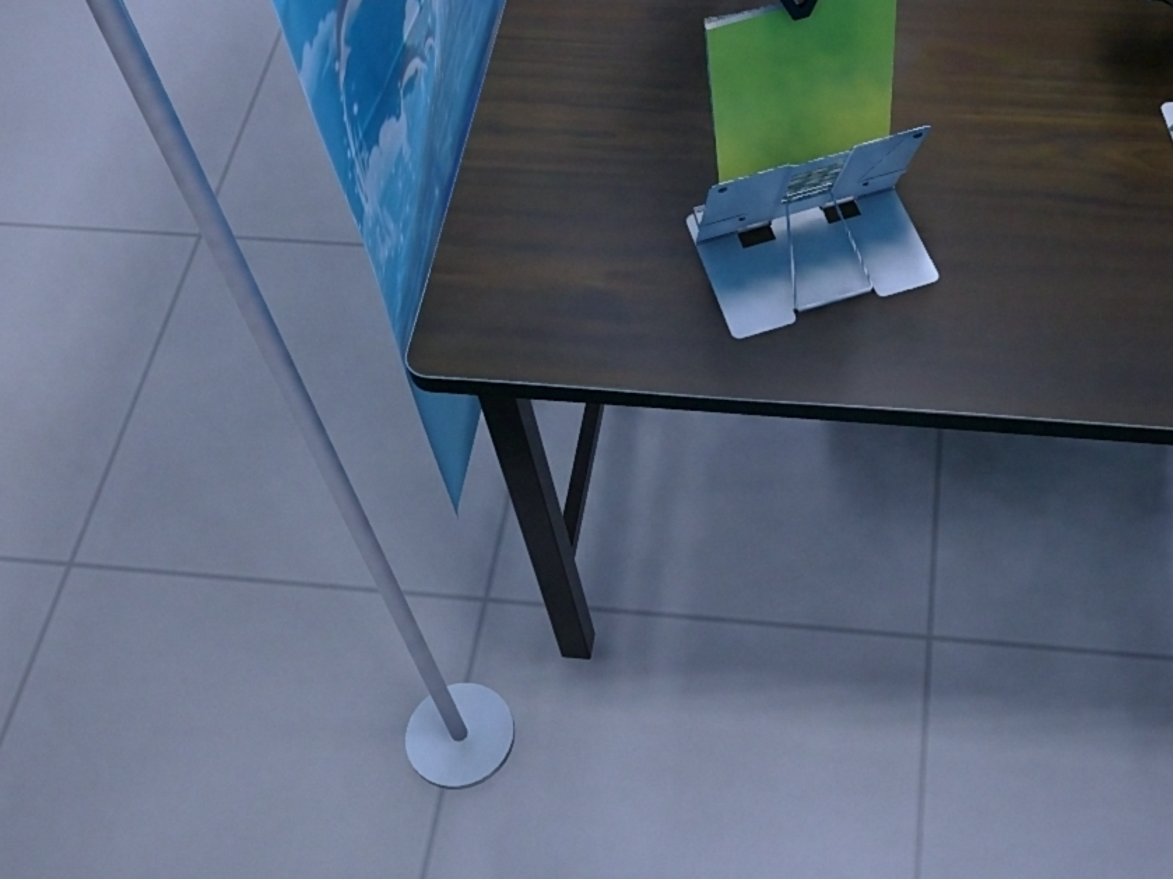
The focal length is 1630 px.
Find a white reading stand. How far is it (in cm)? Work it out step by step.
Pixel: (754, 288)
Edges: (704, 268), (905, 210)
Apparent span = √((905 - 704)² + (268 - 210)²) = 209 px
Physical span ≈ 20.8 cm
Distance = focal length · physical span / apparent span = 1630 · 20.8 / 209 = 162.2 cm
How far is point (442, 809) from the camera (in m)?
2.047
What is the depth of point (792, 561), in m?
2.222
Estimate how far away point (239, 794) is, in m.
2.075
